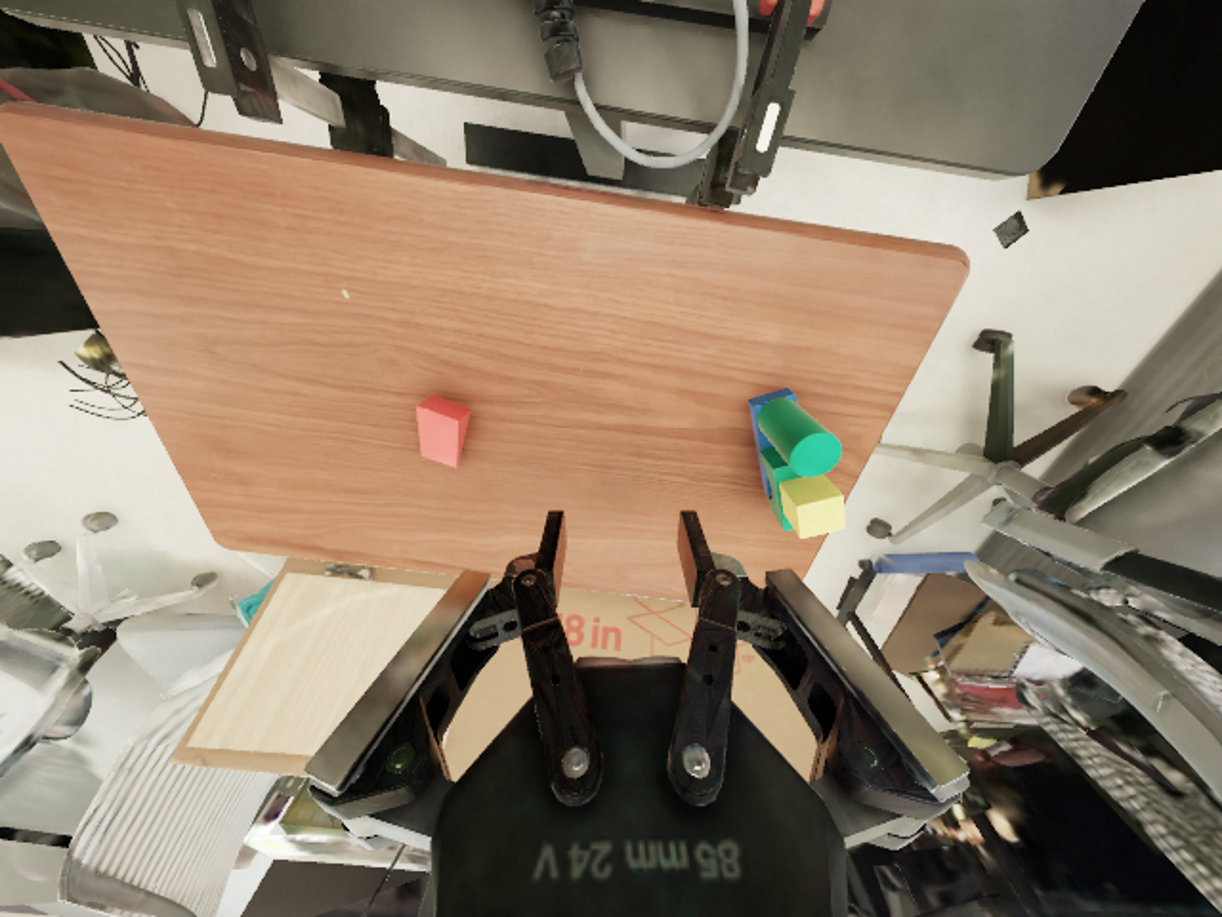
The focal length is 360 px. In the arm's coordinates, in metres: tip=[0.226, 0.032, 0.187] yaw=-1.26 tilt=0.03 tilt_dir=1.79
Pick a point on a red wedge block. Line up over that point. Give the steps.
Red wedge block: at (438, 430)
Where the gripper would land: (621, 419)
Error right in the picture ≈ -0.140 m
Error up in the picture ≈ -0.003 m
Picture right, in the arm's axes = (cos(yaw), sin(yaw)) = (cos(-1.26), sin(-1.26)) = (0.306, -0.952)
Picture up, in the arm's axes = (-sin(yaw), cos(yaw)) = (0.952, 0.306)
Move = error right × picture right + error up × picture up = -0.140 × (0.306, -0.952) + (-0.003) × (0.952, 0.306) = (-0.046, 0.132) m
Goal = tip + move = (0.226, 0.032) + (-0.046, 0.132) = (0.180, 0.164) m
Distance to move = √((-0.046)² + 0.132²) = 0.140 m
Lined up before the move (within 0.02 m)? 0.140 ≥ 0.02, so no
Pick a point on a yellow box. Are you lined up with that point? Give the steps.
Yellow box: at (823, 507)
Where the gripper would land: (621, 419)
Error right in the picture ≈ 0.129 m
Error up in the picture ≈ -0.027 m
Picture right, in the arm's axes = (cos(yaw), sin(yaw)) = (cos(-1.26), sin(-1.26)) = (0.306, -0.952)
Picture up, in the arm's axes = (-sin(yaw), cos(yaw)) = (0.952, 0.306)
Move = error right × picture right + error up × picture up = 0.129 × (0.306, -0.952) + (-0.027) × (0.952, 0.306) = (0.014, -0.131) m
Goal = tip + move = (0.226, 0.032) + (0.014, -0.131) = (0.240, -0.099) m
Distance to move = √(0.014² + (-0.131)²) = 0.132 m
Lined up (within 0.02 m)? 0.132 ≥ 0.02, so no
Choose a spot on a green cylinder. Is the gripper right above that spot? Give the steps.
Green cylinder: at (781, 421)
Where the gripper would land: (621, 419)
Error right in the picture ≈ 0.102 m
Error up in the picture ≈ 0.021 m
Picture right, in the arm's axes = (cos(yaw), sin(yaw)) = (cos(-1.26), sin(-1.26)) = (0.306, -0.952)
Picture up, in the arm's axes = (-sin(yaw), cos(yaw)) = (0.952, 0.306)
Move = error right × picture right + error up × picture up = 0.102 × (0.306, -0.952) + 0.021 × (0.952, 0.306) = (0.051, -0.091) m
Goal = tip + move = (0.226, 0.032) + (0.051, -0.091) = (0.277, -0.059) m
Distance to move = √(0.051² + (-0.091)²) = 0.104 m
Lined up (within 0.02 m)? 0.104 ≥ 0.02, so no
